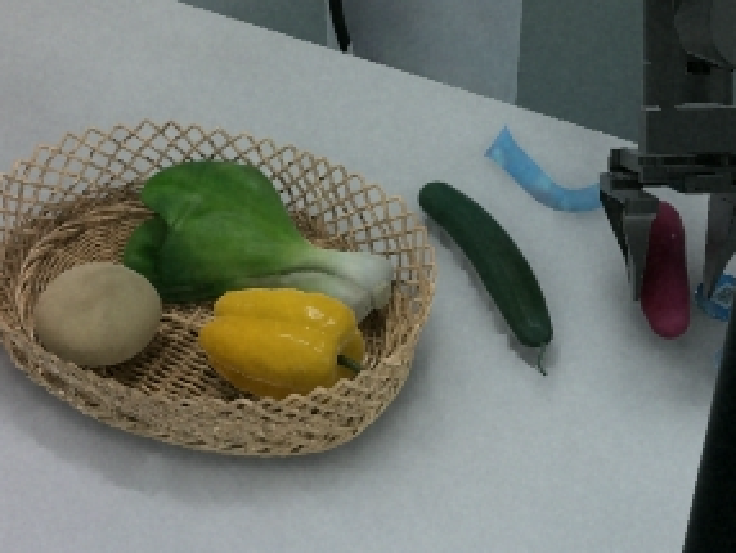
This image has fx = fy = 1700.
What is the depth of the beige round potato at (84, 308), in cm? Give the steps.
Real size ≈ 7.2 cm
Endpoints: (46, 290), (149, 341)
Size in the image = √((149 - 46)² + (341 - 290)²) = 115 px
Depth = focal length · real size / size in the image = 1700 · 7.2 / 115 = 106.4 cm
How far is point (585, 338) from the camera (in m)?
1.12
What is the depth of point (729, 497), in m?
0.62
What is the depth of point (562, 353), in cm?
111.1
